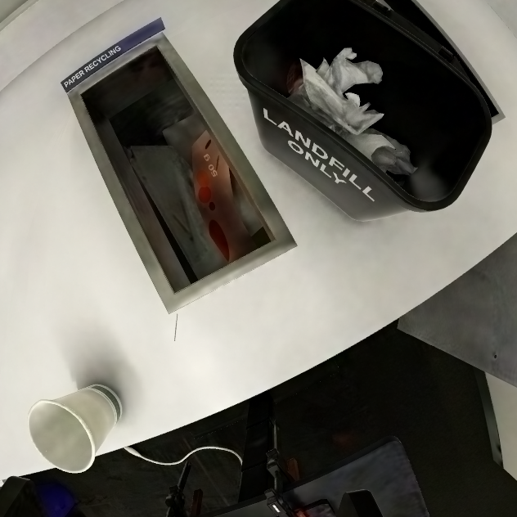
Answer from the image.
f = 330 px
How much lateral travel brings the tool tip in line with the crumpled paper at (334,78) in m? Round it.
I'd say 0.11 m right.
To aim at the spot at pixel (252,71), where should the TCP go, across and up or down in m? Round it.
Move 0.04 m right and 0.20 m up to align with the spot at pixel (252,71).
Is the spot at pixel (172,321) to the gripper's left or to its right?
Left, no doubt.
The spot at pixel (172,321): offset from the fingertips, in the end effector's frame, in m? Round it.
Using the gripper's own axes, the move from the fingertips to the spot at pixel (172,321) is 0.04 m left, 0.04 m down and 0.29 m forward.
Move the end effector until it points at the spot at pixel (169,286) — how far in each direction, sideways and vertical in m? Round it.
Shift 0.05 m left and 0.00 m up.
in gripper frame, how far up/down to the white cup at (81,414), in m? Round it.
In the end effector's frame, the vertical correction needed to align with the white cup at (81,414) is 0.11 m down.
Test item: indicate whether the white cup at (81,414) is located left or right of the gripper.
For the white cup at (81,414), it's left.
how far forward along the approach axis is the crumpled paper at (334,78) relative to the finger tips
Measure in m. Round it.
Still 0.19 m.
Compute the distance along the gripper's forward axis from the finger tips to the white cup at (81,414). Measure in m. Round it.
0.19 m ahead.
